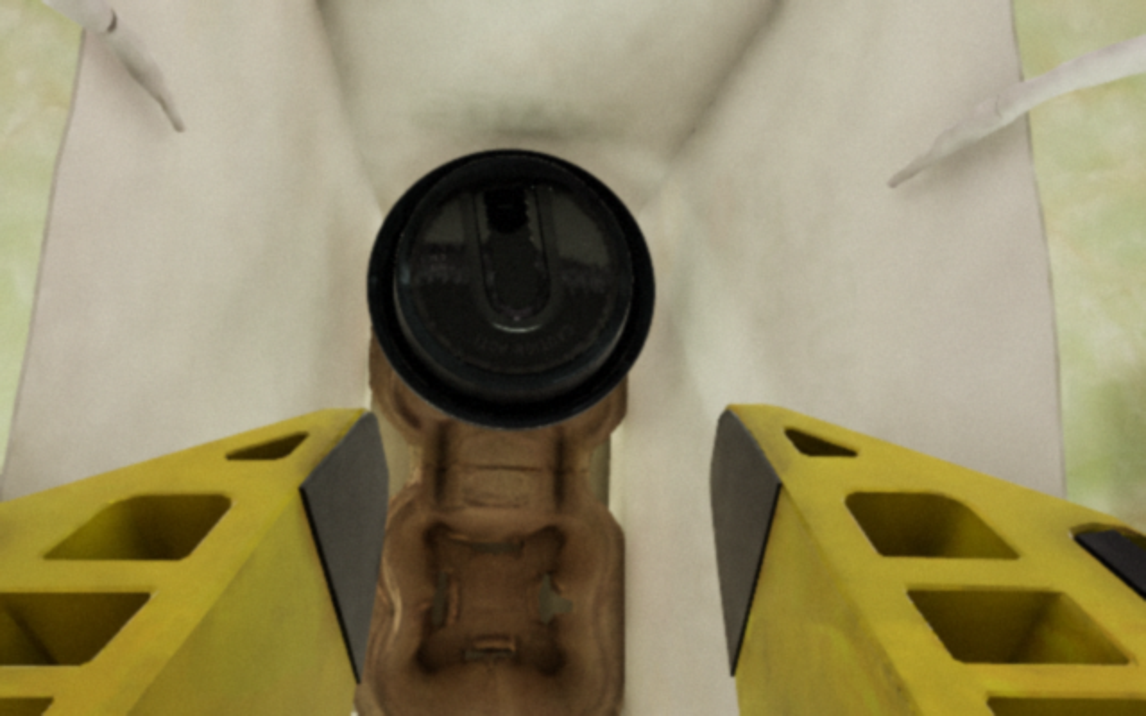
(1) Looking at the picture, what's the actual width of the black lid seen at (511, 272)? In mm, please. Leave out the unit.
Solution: 89
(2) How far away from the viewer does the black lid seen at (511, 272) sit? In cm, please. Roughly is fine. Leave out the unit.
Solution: 23
